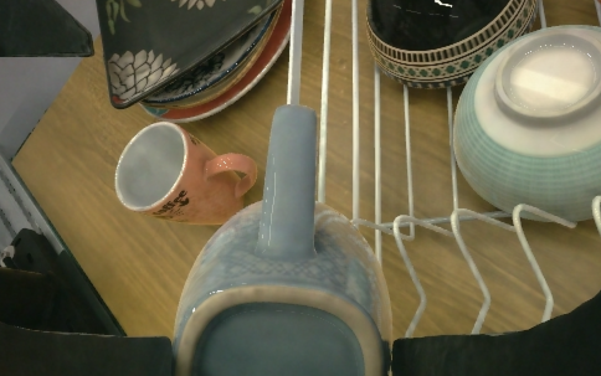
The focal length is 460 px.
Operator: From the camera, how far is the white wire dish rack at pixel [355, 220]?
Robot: Approx. 240 millimeters.
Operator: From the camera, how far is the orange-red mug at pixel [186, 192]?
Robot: Approx. 317 millimeters.
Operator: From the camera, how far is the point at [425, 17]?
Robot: Approx. 274 millimeters.
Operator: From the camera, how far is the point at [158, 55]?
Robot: Approx. 432 millimeters.
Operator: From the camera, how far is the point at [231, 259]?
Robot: Approx. 105 millimeters.
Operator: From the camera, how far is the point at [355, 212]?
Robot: Approx. 274 millimeters.
